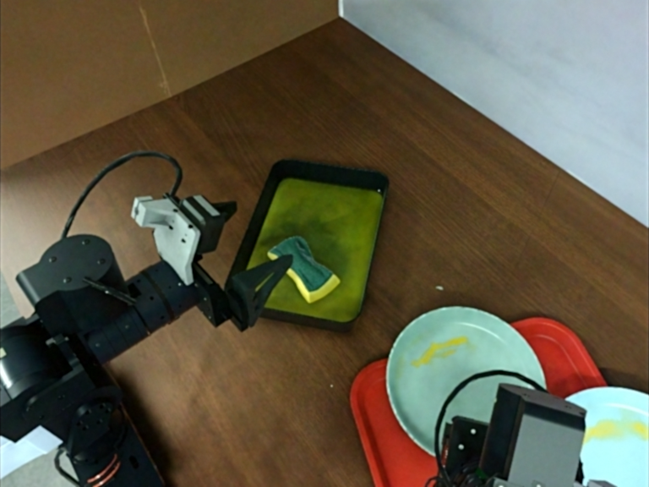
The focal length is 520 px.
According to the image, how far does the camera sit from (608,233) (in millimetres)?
771

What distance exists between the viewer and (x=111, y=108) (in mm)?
937

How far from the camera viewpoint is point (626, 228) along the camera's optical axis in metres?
0.776

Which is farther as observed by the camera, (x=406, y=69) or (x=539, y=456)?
(x=406, y=69)

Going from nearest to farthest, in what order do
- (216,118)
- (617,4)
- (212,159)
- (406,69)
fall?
(617,4)
(212,159)
(216,118)
(406,69)

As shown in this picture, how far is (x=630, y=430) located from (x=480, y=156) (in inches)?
18.36

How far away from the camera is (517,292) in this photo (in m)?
0.718

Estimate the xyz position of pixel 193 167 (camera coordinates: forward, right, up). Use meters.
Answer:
(0.882, -0.221, 0.128)

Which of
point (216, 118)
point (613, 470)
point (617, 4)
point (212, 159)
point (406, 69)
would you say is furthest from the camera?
point (406, 69)

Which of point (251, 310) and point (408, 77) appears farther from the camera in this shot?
point (408, 77)

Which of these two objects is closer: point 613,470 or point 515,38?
point 613,470

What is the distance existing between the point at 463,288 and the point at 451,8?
0.482 metres

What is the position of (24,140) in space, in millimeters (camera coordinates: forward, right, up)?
(882, -509, 174)

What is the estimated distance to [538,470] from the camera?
1.014ft

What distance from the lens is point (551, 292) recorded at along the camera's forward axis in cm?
71.6

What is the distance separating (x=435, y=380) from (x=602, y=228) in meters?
0.370

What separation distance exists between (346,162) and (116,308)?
0.525 metres

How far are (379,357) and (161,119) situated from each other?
60.1cm

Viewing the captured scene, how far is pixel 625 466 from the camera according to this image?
56.6cm

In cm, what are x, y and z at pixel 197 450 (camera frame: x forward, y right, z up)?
(60.7, -14.9, -24.1)

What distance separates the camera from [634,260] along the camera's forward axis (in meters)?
0.742

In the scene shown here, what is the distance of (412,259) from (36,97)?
25.95 inches

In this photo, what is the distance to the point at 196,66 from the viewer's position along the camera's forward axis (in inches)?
38.87
